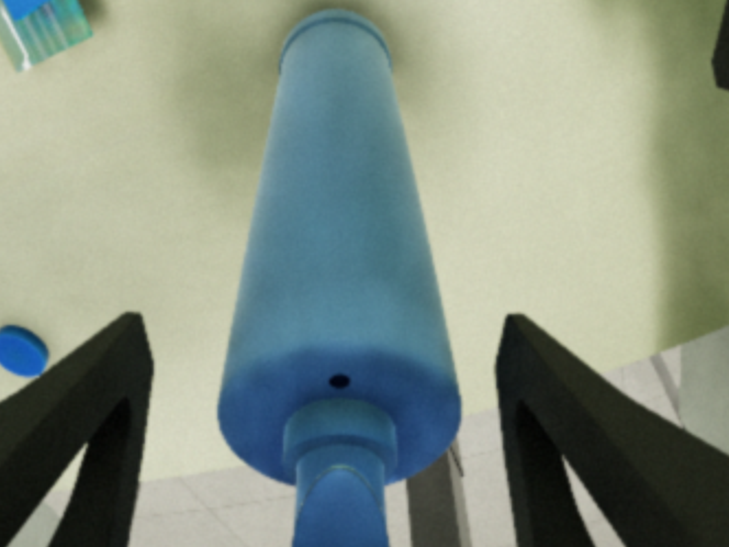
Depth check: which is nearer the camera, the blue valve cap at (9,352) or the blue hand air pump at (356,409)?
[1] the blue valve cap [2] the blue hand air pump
2
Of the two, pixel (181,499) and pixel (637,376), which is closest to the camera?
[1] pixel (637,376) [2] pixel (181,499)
1
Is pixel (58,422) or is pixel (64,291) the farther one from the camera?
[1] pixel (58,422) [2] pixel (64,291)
2
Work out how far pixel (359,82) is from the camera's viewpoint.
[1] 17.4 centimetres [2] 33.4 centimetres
1
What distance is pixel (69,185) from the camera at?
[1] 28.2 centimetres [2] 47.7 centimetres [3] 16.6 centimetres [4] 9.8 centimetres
1
